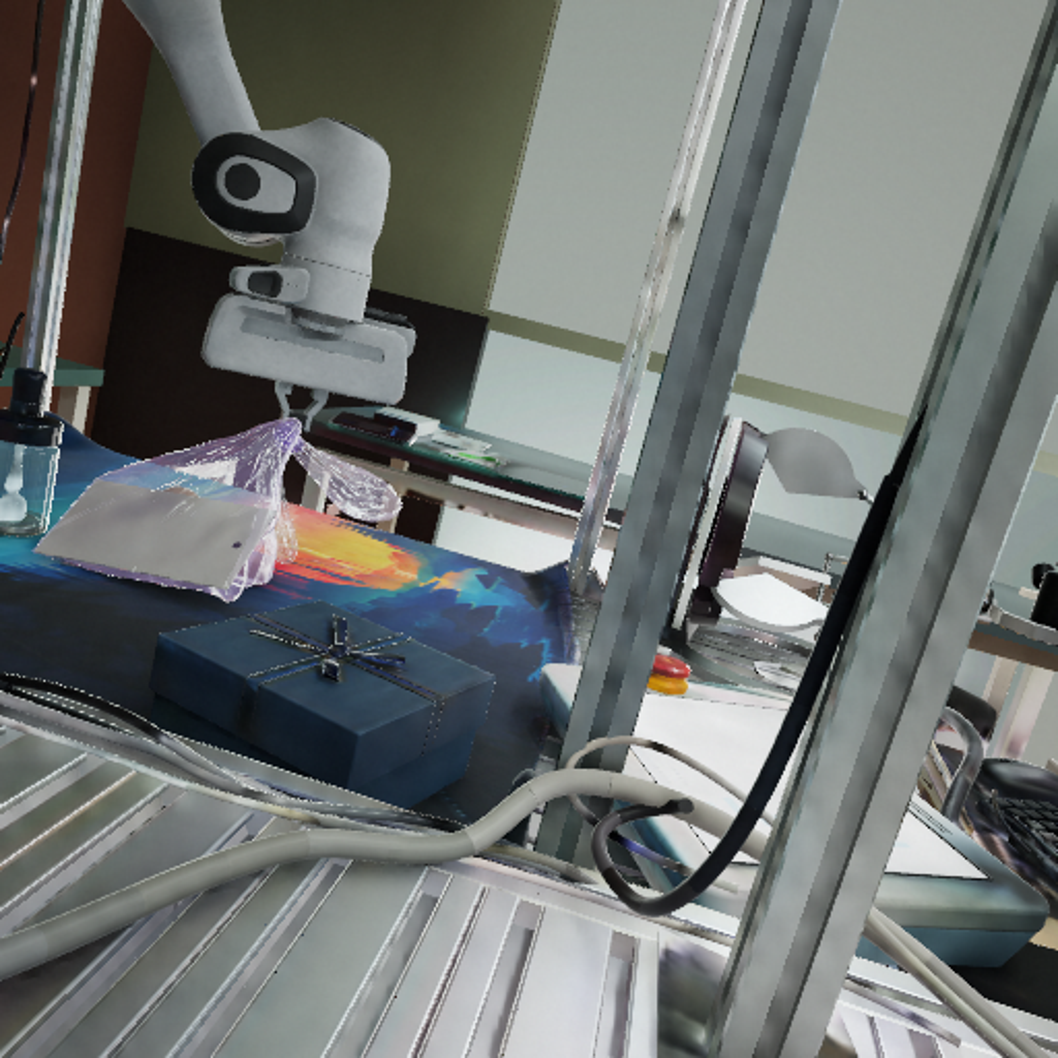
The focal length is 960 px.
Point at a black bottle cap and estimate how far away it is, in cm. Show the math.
Location: (44, 428)
Edge pixels: (30, 367), (30, 445)
Size in pixels = 445 - 367 = 78 px
True size ≈ 7.1 cm
Depth = focal length * true size / size in pixels = 960 * 7.1 / 78 = 87.4 cm
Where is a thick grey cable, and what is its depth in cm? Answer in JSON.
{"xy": [77, 928], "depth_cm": 30.0}
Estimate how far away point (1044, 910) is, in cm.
55.9
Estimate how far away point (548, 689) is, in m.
0.757
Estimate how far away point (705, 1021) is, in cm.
34.5
